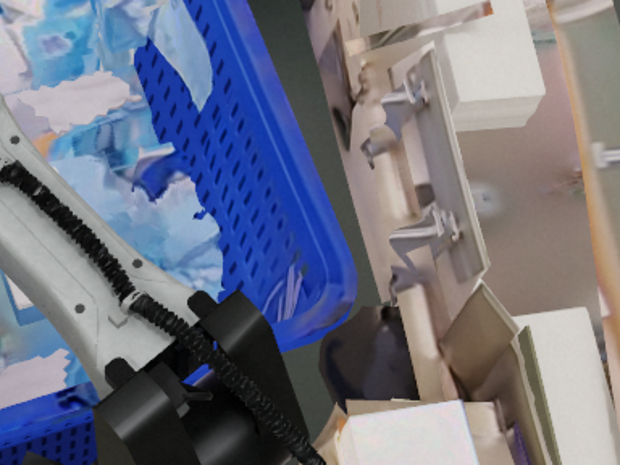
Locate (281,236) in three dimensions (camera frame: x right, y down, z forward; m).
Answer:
(-0.029, 0.004, 1.446)

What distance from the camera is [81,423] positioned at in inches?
63.29

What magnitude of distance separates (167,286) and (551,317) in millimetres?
600

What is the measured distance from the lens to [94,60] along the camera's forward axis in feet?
5.291

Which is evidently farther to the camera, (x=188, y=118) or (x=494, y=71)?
(x=188, y=118)

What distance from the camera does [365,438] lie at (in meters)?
1.045

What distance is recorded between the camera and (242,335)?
668 mm

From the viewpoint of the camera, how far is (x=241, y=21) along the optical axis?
143.8cm

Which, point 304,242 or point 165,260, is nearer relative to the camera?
point 304,242

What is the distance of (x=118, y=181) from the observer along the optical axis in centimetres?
166.2

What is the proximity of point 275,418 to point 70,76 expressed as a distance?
3.421 ft

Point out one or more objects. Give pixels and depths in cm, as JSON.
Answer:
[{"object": "wrapped pack", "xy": [160, 199], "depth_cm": 160.6}]

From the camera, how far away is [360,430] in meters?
1.047

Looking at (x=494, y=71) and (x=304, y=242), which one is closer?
(x=494, y=71)

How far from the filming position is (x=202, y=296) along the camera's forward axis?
26.57 inches

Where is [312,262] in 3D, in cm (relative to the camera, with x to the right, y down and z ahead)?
(0.2, 2.9, 139.0)

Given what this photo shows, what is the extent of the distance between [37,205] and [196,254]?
34.65 inches

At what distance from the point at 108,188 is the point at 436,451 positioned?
68.7 centimetres
